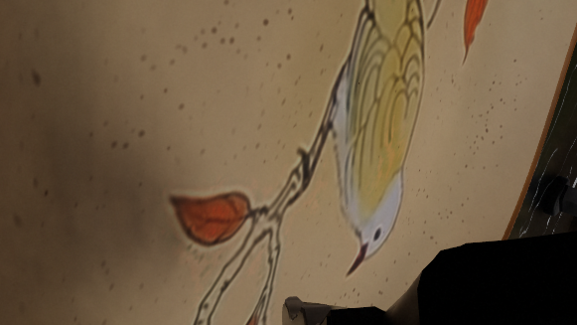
The distance between the camera and the surface at (170, 123) comes out to 9.5 centimetres.
Seen from the camera, of the surface at (560, 33) and the surface at (34, 176) the further one is the surface at (560, 33).
The image puts the surface at (260, 61) at a depth of 10.8 centimetres.
The surface at (560, 33) and the surface at (34, 176) sit about 17.4 centimetres from each other.
Of the surface at (14, 255) and the surface at (503, 42), the one in front from the camera's view is the surface at (14, 255).
The surface at (156, 83) has a depth from the camera of 9.1 centimetres.
Measured point to point, the surface at (156, 83) and the surface at (14, 255) are 3.1 centimetres apart.
